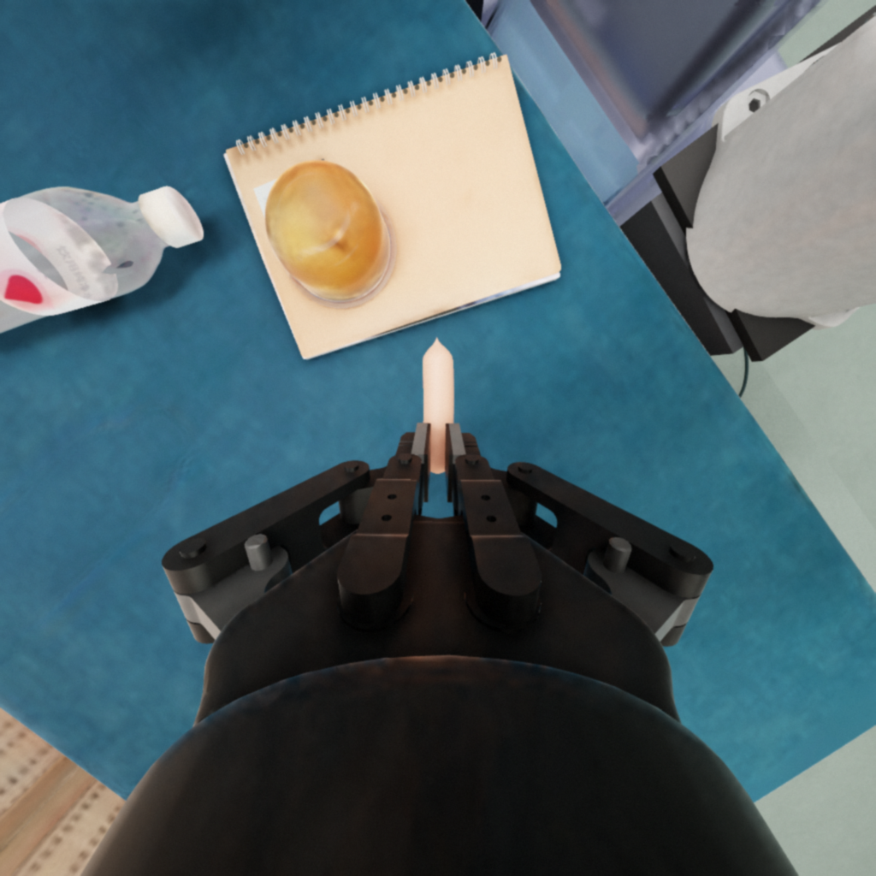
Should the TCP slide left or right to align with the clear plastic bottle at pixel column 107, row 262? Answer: left
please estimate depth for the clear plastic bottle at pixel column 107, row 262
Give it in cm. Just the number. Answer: 20.4
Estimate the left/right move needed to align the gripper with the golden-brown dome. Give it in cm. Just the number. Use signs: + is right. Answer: -7.4
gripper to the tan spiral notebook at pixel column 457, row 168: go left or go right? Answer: right
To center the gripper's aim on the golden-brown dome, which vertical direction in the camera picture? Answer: up
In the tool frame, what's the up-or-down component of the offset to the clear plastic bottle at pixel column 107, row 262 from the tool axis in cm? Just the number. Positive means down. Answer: -8.6
